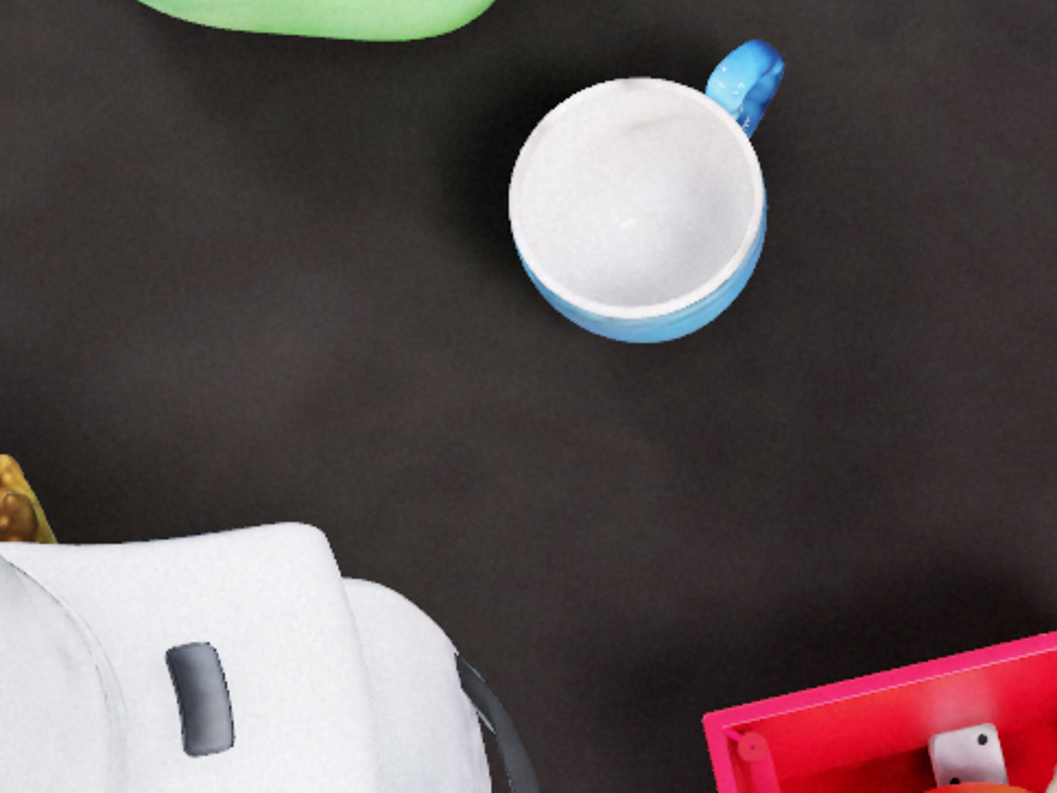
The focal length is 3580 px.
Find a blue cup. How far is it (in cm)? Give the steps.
Pixel: (658, 173)
Edges: (622, 340), (653, 78)
Span in pixels = √((653 − 622)² + (340 − 78)²) = 264 px
Actual span ≈ 6.2 cm
Distance = focal length × actual span / span in pixels = 3580 × 6.2 / 264 = 84.1 cm
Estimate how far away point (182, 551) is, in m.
0.681
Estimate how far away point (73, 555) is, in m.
0.676
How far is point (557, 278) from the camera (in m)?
0.864
